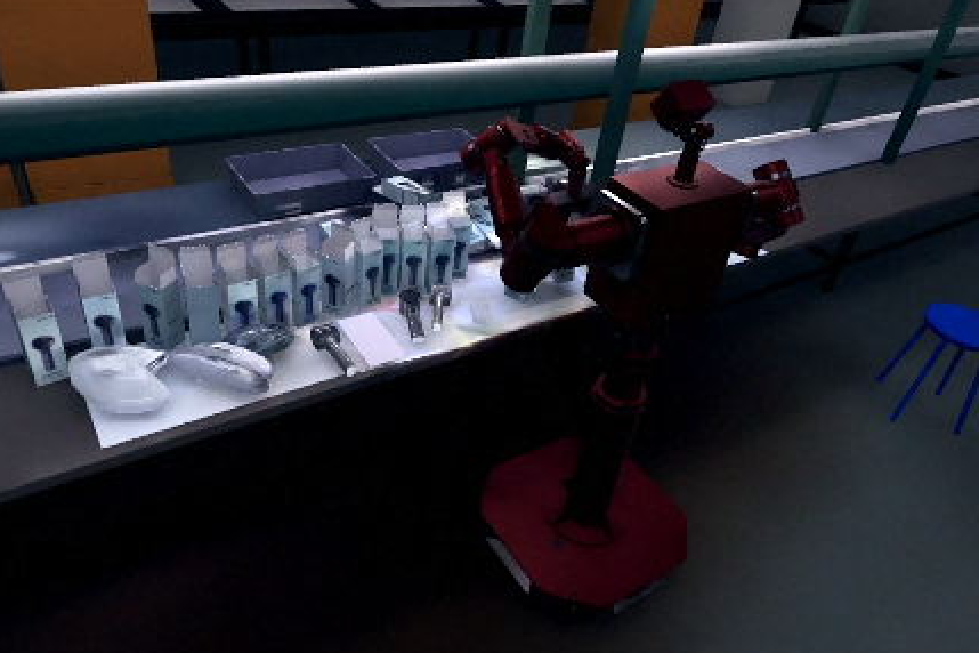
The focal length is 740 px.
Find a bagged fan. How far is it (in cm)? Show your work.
Position in the image: (217, 368)
Opposite edges: (172, 356), (269, 388)
Size in the image = √((269 - 172)² + (388 - 356)²) = 102 px
True size ≈ 23.9 cm
Depth = focal length × true size / size in the image = 740 × 23.9 / 102 = 173.4 cm
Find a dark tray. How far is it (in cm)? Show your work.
Position in the image: (279, 176)
Opposite edges: (235, 189), (371, 171)
Size in the image = √((371 - 235)² + (189 - 171)²) = 137 px
True size ≈ 45.0 cm
Depth = focal length × true size / size in the image = 740 × 45.0 / 137 = 243.1 cm
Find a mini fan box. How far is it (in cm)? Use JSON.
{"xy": [437, 268], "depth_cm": 209.9}
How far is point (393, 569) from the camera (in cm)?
224.9
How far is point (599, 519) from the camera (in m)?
2.16
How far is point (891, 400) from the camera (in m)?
3.28
